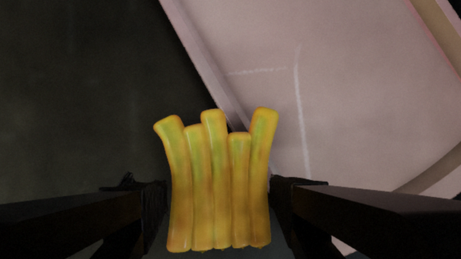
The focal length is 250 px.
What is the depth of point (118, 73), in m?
0.15
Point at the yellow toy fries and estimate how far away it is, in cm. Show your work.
Location: (218, 175)
Opposite edges: (215, 108), (224, 248)
Apparent size = √((224 − 215)² + (248 − 108)²) = 140 px
True size ≈ 5.6 cm
Depth = focal length × true size / apparent size = 250 × 5.6 / 140 = 10.0 cm
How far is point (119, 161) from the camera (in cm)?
14.2
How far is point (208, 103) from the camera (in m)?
0.15
